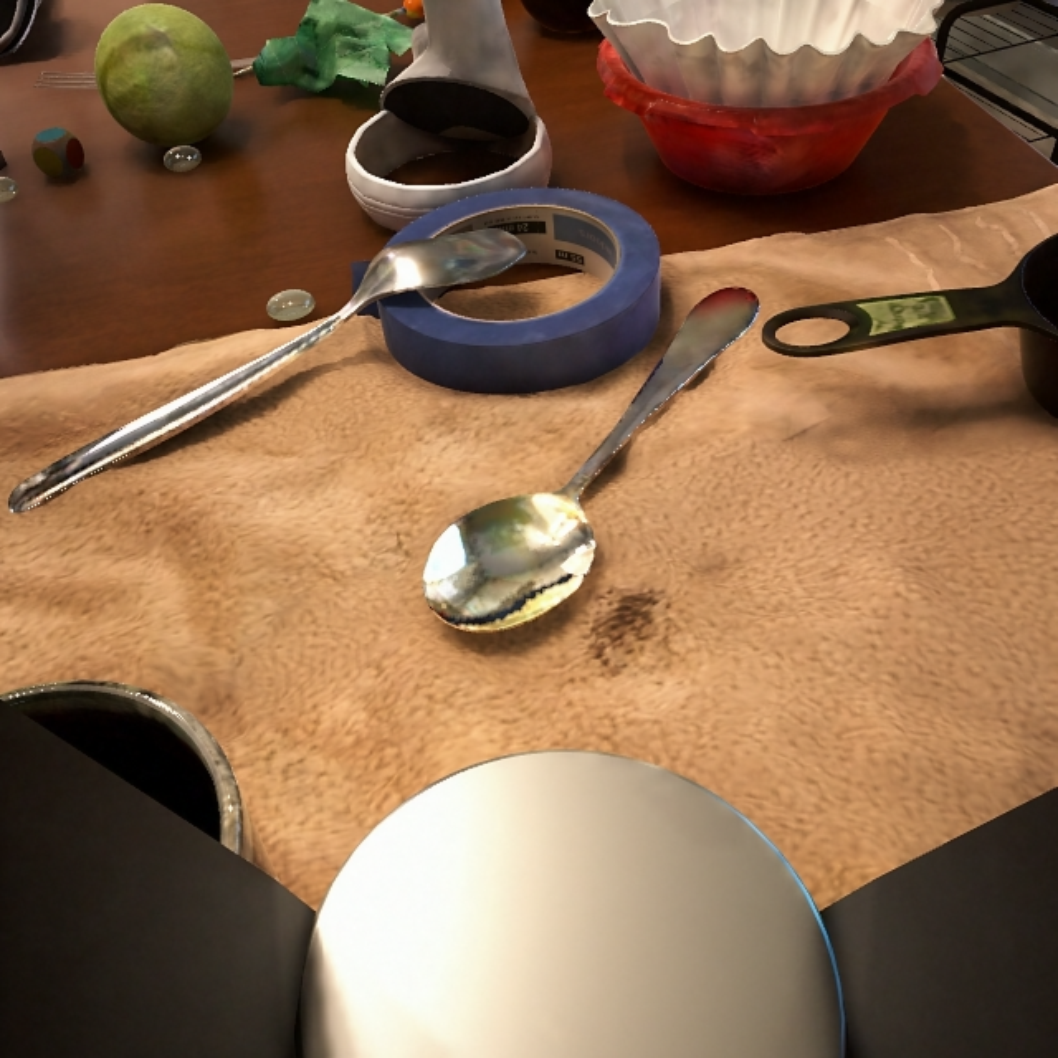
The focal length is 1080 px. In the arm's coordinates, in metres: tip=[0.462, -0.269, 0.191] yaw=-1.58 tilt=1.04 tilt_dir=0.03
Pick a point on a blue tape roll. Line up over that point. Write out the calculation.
Blue tape roll: at (620, 238)
Where the gripper would land: below the image
Gap right in the image ≈ 0.024 m
Gap up in the image ≈ 0.325 m
Image right, in the arm's axes = (cos(yaw), sin(yaw)) = (cos(-1.58), sin(-1.58)) = (-0.009, -1.000)
Image up, in the arm's axes = (-sin(yaw), cos(yaw)) = (1.000, -0.009)
Move = gap right × image right + gap up × image up = 0.024 × (-0.009, -1.000) + 0.325 × (1.000, -0.009) = (0.325, -0.027) m
Goal = tip + move = (0.462, -0.269) + (0.325, -0.027) = (0.787, -0.296) m
Length of the move = √(0.325² + (-0.027)²) = 0.326 m
Lined up before moving (within 0.02 m)? 0.326 ≥ 0.02, so no
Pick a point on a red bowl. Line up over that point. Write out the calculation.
Red bowl: at (748, 152)
Where the gripper would land: below the image
Gap right in the image ≈ 0.080 m
Gap up in the image ≈ 0.388 m
Image right, in the arm's axes = (cos(yaw), sin(yaw)) = (cos(-1.58), sin(-1.58)) = (-0.009, -1.000)
Image up, in the arm's axes = (-sin(yaw), cos(yaw)) = (1.000, -0.009)
Move = gap right × image right + gap up × image up = 0.080 × (-0.009, -1.000) + 0.388 × (1.000, -0.009) = (0.387, -0.083) m
Goal = tip + move = (0.462, -0.269) + (0.387, -0.083) = (0.849, -0.352) m
Length of the move = √(0.387² + (-0.083)²) = 0.396 m
Lined up before moving (within 0.02 m)? 0.396 ≥ 0.02, so no
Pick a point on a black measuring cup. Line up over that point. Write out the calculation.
Black measuring cup: at (1035, 278)
Where the gripper would land: below the image
Gap right in the image ≈ 0.158 m
Gap up in the image ≈ 0.271 m
Image right, in the arm's axes = (cos(yaw), sin(yaw)) = (cos(-1.58), sin(-1.58)) = (-0.009, -1.000)
Image up, in the arm's axes = (-sin(yaw), cos(yaw)) = (1.000, -0.009)
Move = gap right × image right + gap up × image up = 0.158 × (-0.009, -1.000) + 0.271 × (1.000, -0.009) = (0.270, -0.160) m
Goal = tip + move = (0.462, -0.269) + (0.270, -0.160) = (0.732, -0.429) m
Length of the move = √(0.270² + (-0.160)²) = 0.314 m
Lined up before moving (within 0.02 m)? 0.314 ≥ 0.02, so no
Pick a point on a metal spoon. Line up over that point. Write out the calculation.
Metal spoon: at (412, 262)
Where the gripper would land: below the image
Gap right in the image ≈ -0.052 m
Gap up in the image ≈ 0.301 m
Image right, in the arm's axes = (cos(yaw), sin(yaw)) = (cos(-1.58), sin(-1.58)) = (-0.009, -1.000)
Image up, in the arm's axes = (-sin(yaw), cos(yaw)) = (1.000, -0.009)
Move = gap right × image right + gap up × image up = -0.052 × (-0.009, -1.000) + 0.301 × (1.000, -0.009) = (0.301, 0.049) m
Goal = tip + move = (0.462, -0.269) + (0.301, 0.049) = (0.763, -0.220) m
Length of the move = √(0.301² + 0.049²) = 0.305 m
Lined up before moving (within 0.02 m)? 0.305 ≥ 0.02, so no
